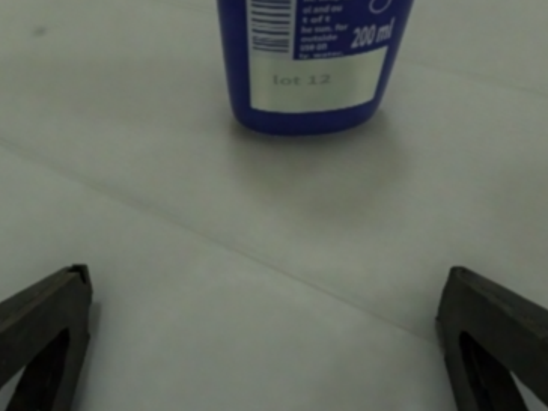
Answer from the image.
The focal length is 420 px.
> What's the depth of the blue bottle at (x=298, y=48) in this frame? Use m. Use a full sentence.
In this image, the depth of the blue bottle at (x=298, y=48) is roughly 0.106 meters.
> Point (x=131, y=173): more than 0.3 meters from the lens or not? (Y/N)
N
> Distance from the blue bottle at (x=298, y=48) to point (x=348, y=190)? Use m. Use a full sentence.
Point (x=348, y=190) and the blue bottle at (x=298, y=48) sit about 0.044 meters from each other.
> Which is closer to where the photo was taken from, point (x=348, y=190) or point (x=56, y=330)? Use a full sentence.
From the camera's viewpoint, the closer of point (x=348, y=190) and point (x=56, y=330) is point (x=56, y=330).
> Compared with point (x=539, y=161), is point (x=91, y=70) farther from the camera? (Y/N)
Y
